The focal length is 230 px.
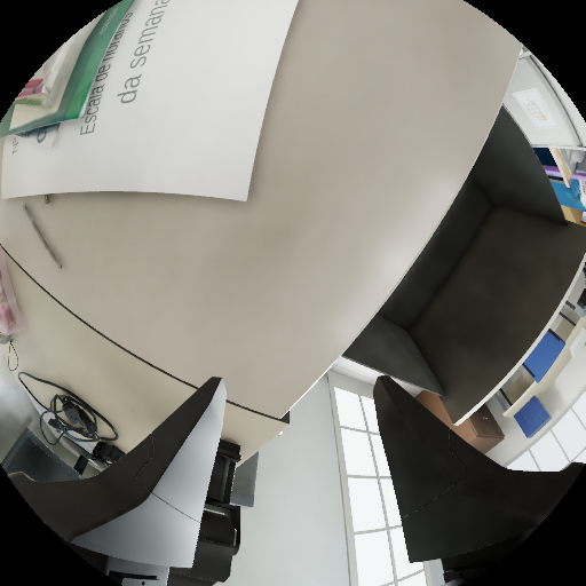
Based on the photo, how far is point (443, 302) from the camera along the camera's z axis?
1.535ft

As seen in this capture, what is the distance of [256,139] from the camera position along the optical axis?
0.102 metres

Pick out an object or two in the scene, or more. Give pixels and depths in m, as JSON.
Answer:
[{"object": "black cable", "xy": [93, 430], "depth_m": 0.208}]

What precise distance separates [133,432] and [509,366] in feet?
1.964

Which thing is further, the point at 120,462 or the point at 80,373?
the point at 80,373

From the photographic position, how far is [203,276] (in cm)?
13.9

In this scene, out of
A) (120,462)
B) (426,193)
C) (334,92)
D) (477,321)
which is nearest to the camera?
(120,462)

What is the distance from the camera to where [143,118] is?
0.088 m

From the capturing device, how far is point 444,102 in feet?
0.282

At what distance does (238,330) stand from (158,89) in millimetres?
165

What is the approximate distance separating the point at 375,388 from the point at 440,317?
487 mm

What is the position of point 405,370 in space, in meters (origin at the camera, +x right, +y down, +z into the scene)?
(0.193, 0.132, 0.354)

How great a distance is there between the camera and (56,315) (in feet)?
0.519

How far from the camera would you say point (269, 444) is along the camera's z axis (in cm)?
110.6

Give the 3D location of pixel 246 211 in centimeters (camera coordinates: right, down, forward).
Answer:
(-2.6, -4.5, 12.2)

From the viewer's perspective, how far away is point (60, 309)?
15.5 cm

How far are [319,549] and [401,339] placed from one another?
1.154m

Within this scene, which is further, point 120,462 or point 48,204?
point 48,204
